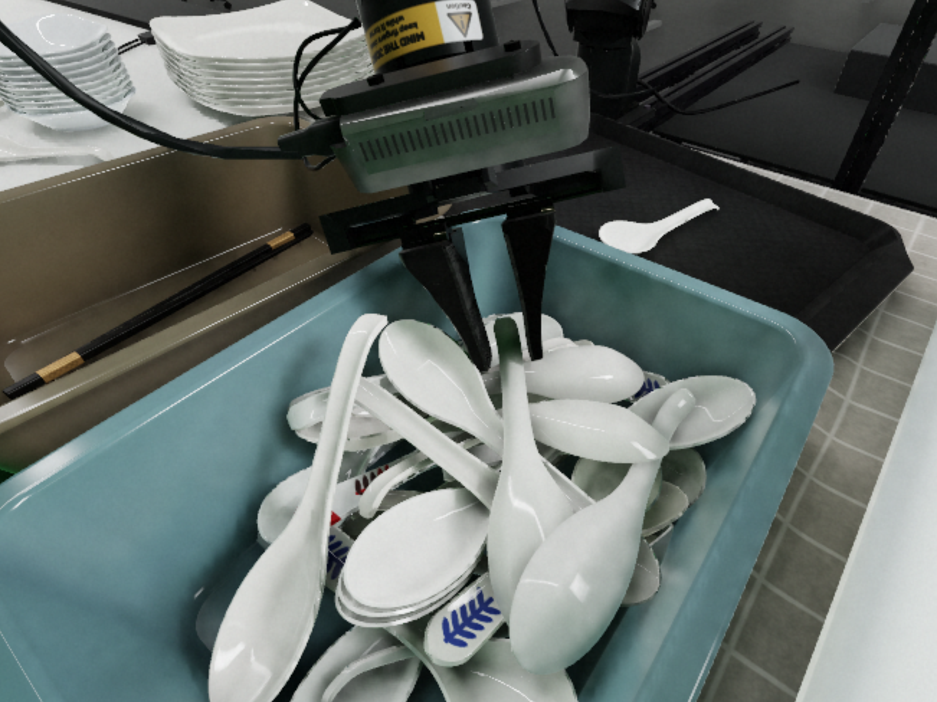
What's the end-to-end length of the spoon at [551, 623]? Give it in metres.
0.095
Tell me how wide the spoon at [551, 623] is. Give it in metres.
0.036
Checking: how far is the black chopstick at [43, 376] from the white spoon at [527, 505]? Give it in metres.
0.331
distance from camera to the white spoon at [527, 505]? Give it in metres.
0.211
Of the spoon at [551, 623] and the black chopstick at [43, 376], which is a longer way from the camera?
black chopstick
